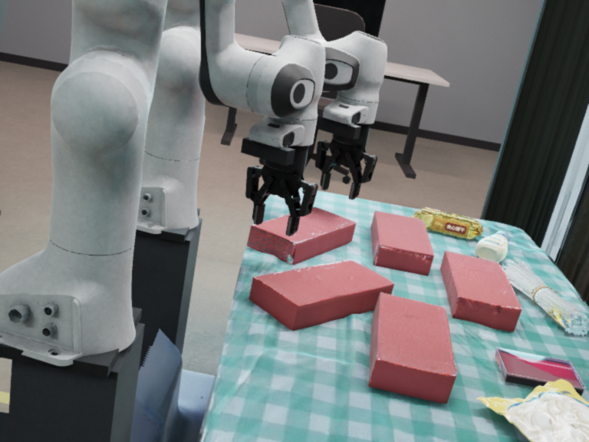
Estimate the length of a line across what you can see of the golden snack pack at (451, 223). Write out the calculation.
Real size ≈ 17.5 cm
Endpoints: (413, 215), (483, 231)
Size in pixels = sqrt((483 - 413)^2 + (231 - 215)^2) = 72 px
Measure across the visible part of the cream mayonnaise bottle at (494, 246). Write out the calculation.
Real size ≈ 7.0 cm
Endpoints: (477, 243), (507, 250)
Size in pixels = sqrt((507 - 477)^2 + (250 - 243)^2) = 31 px
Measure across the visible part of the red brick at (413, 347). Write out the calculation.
Real size ≈ 12.8 cm
Endpoints: (371, 338), (453, 357)
Size in pixels = sqrt((453 - 371)^2 + (357 - 338)^2) = 84 px
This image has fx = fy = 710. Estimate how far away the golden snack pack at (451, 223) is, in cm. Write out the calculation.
Distance from the camera = focal length * real size / size in pixels = 710 * 17.5 / 72 = 172.6 cm
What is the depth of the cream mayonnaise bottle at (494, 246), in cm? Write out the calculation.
Distance from the camera = focal length * real size / size in pixels = 710 * 7.0 / 31 = 160.3 cm
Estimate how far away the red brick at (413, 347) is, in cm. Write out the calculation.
Distance from the camera = focal length * real size / size in pixels = 710 * 12.8 / 84 = 108.2 cm
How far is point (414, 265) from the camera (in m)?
1.447
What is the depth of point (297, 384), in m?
0.975
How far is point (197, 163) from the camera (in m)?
1.417
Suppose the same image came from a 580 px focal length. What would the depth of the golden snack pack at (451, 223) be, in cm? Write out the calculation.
Distance from the camera = focal length * real size / size in pixels = 580 * 17.5 / 72 = 141.0 cm
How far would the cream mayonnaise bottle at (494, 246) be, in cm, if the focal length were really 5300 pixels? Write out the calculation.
Distance from the camera = focal length * real size / size in pixels = 5300 * 7.0 / 31 = 1196.8 cm
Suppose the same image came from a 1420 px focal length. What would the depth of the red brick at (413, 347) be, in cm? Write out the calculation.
Distance from the camera = focal length * real size / size in pixels = 1420 * 12.8 / 84 = 216.4 cm
